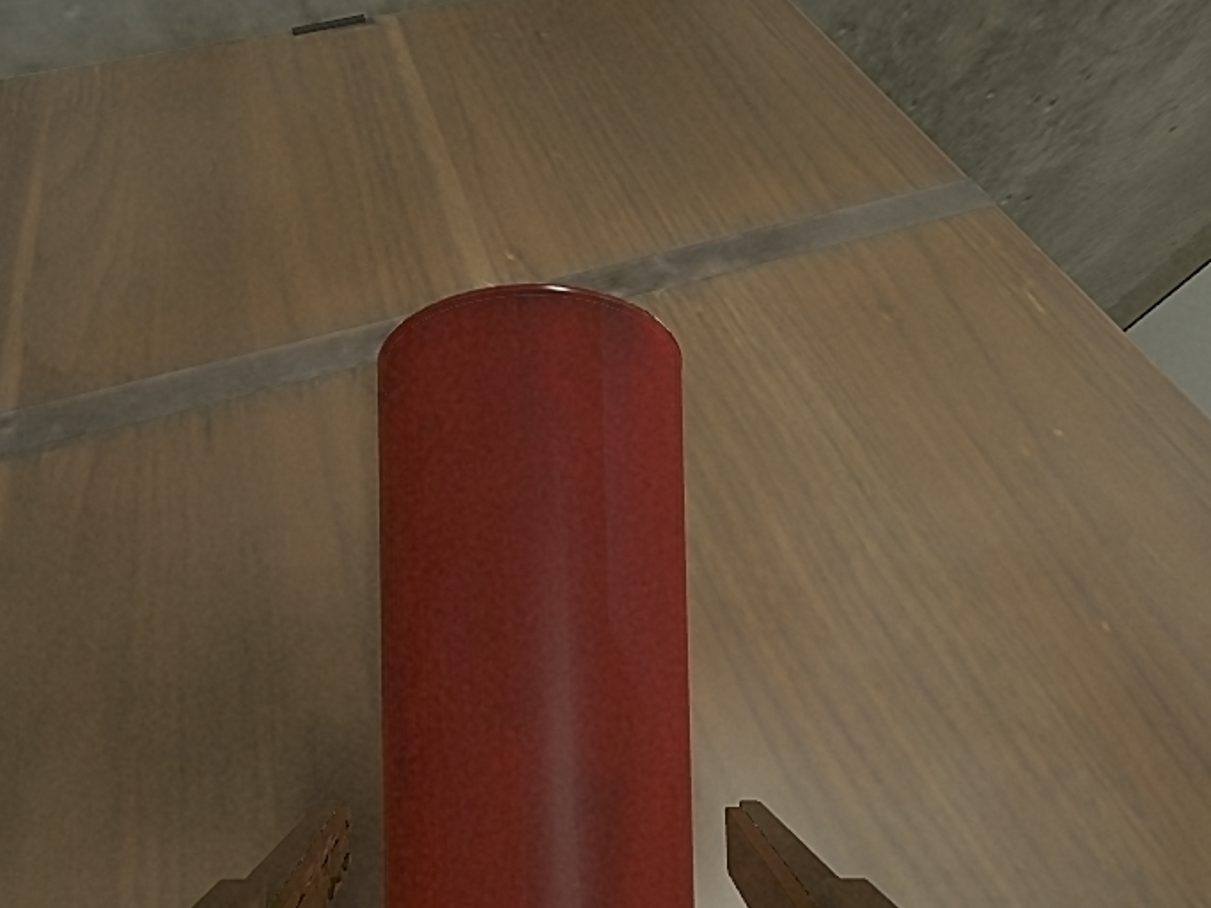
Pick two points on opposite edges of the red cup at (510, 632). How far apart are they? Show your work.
Actual size ≈ 6.1 cm
Edge pixels: (381, 634), (687, 630)
Size in pixels = √((687 − 381)² + (634 − 630)²) = 306 px
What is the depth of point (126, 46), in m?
0.317
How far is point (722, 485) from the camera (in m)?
0.199
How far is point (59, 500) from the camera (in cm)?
19.7
